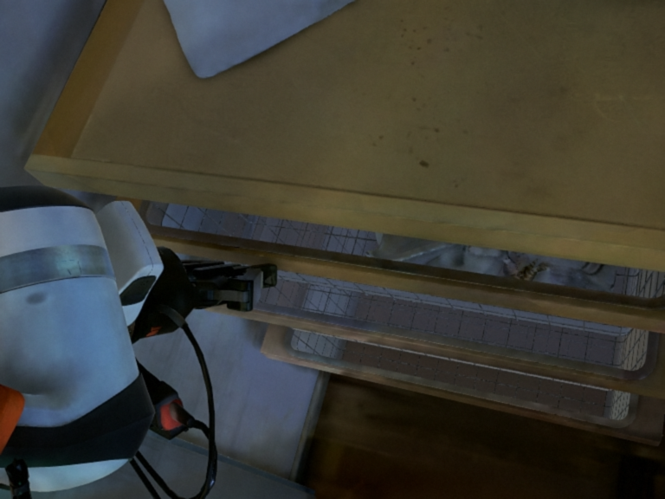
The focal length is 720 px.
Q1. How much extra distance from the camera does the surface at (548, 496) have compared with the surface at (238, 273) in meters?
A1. 0.704 m

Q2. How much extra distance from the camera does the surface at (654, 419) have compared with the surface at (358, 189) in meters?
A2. 0.408 m

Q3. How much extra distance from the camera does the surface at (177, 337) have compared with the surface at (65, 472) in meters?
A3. 0.631 m

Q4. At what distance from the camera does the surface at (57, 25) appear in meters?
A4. 0.734 m

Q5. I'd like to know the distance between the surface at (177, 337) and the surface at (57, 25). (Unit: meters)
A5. 0.460 m

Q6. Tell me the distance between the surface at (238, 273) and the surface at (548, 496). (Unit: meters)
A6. 0.970 m

